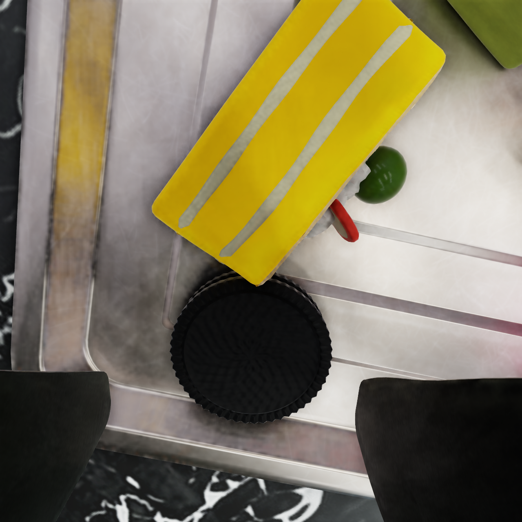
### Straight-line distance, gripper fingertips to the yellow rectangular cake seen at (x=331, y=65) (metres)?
0.070

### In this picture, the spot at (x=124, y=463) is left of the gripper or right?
left

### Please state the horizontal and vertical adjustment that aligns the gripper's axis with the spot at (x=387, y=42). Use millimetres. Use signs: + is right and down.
[30, -70]

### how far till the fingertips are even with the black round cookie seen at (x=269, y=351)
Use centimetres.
1.6

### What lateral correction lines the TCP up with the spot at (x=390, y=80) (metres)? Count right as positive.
0.032

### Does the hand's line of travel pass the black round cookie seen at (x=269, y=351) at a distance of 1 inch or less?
yes

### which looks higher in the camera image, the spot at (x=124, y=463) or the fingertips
the fingertips

